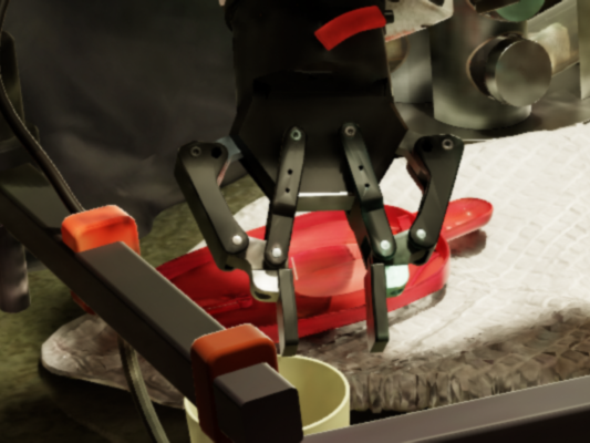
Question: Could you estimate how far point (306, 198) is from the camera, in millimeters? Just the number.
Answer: 1152

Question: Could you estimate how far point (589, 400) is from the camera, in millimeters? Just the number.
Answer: 805

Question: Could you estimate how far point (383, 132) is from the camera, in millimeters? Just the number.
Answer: 1165

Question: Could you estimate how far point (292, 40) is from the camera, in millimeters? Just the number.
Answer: 1150

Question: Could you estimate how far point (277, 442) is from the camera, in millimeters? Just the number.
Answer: 785

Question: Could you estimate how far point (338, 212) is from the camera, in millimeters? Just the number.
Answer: 1524

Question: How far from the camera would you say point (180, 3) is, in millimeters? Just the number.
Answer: 1680

